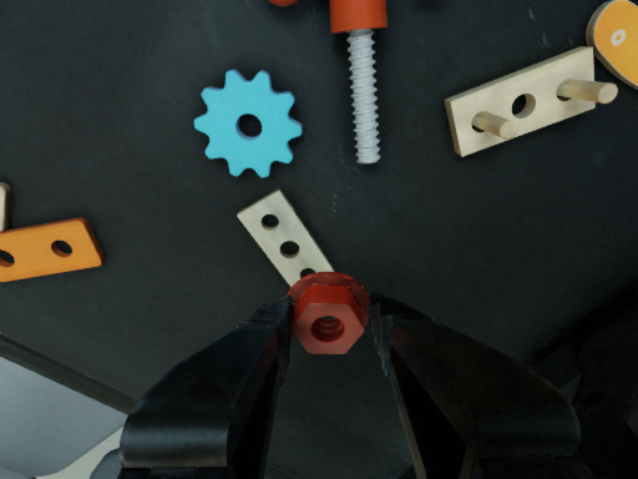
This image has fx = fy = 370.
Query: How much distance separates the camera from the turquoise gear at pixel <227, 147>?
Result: 7.7 inches
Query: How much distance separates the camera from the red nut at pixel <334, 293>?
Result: 5.4 inches
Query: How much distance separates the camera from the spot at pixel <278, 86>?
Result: 7.5 inches
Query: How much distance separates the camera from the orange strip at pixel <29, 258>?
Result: 8.8 inches
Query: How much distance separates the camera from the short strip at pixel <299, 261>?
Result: 9.2 inches
